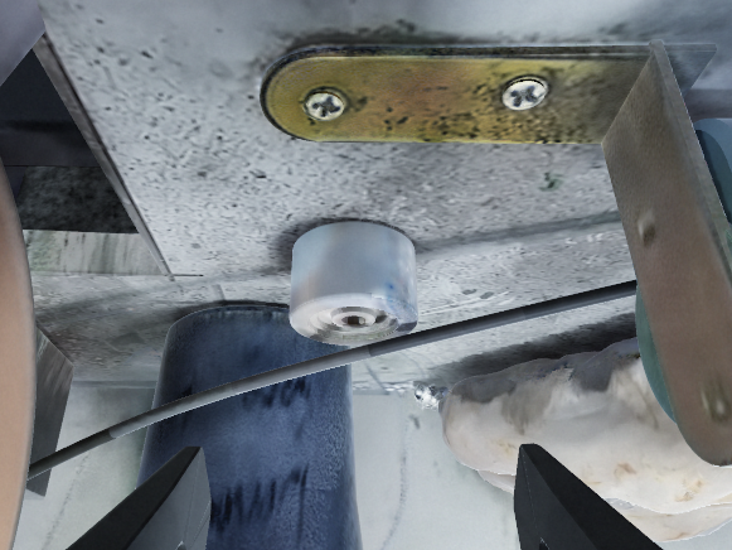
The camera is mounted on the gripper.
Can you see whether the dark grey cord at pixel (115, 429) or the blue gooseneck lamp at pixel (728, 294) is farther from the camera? The dark grey cord sits farther back.
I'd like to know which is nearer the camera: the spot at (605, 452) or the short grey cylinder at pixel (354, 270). Going with the short grey cylinder at pixel (354, 270).
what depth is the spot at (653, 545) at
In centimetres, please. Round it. The camera is 7 centimetres from the spot at (653, 545).
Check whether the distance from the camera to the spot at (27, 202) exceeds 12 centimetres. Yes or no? yes
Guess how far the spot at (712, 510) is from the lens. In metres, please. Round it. Roughly 0.21 metres from the viewpoint.
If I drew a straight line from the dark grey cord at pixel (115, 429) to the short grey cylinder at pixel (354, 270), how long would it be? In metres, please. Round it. My estimate is 0.08 metres.
